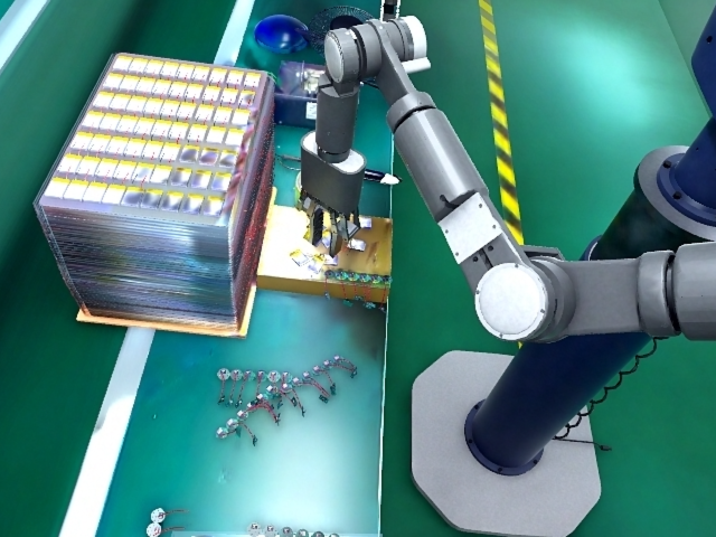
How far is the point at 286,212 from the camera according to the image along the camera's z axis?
1014 millimetres

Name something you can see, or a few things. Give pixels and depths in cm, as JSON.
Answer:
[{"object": "battery tray", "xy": [141, 213], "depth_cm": 71.0}, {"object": "wooden board", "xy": [248, 309], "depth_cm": 93.5}, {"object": "tan rectangular block", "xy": [379, 236], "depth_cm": 100.4}]

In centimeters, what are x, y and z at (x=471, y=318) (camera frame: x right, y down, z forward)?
(35.2, 15.4, 187.7)

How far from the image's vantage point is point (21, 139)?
43.77 inches

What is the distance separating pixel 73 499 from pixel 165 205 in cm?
38.5

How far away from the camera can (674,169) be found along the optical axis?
85.1 centimetres

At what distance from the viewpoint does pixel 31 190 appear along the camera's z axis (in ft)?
3.424

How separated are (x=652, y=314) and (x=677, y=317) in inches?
0.75

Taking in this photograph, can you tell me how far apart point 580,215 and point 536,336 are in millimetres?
1787

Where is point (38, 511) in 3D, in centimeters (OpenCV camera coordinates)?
(-39.5, 30.0, 74.9)

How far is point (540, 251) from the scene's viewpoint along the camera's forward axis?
2.059 ft

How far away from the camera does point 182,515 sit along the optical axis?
0.757 meters

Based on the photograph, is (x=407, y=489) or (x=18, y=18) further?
(x=407, y=489)

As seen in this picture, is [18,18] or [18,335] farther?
[18,18]

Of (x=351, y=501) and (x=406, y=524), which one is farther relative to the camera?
(x=406, y=524)

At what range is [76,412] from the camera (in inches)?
32.55

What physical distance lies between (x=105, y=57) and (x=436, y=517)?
51.67 inches

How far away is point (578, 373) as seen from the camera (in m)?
1.129
